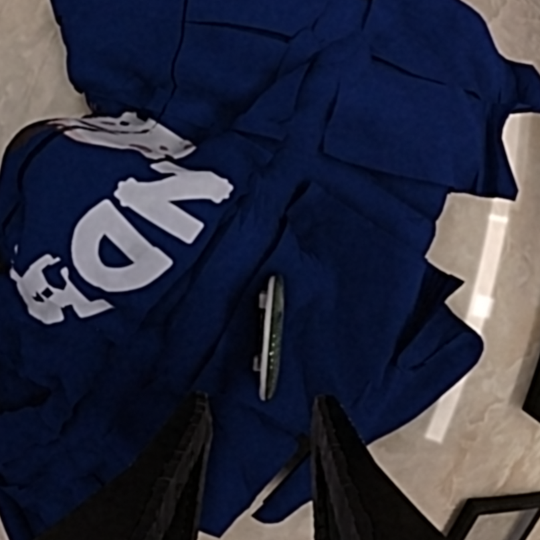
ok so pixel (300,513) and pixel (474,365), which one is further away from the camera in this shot Pixel (300,513).
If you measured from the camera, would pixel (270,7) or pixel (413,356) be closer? Pixel (270,7).
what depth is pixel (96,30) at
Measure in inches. 5.3 inches.
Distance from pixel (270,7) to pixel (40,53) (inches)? 5.7 inches.
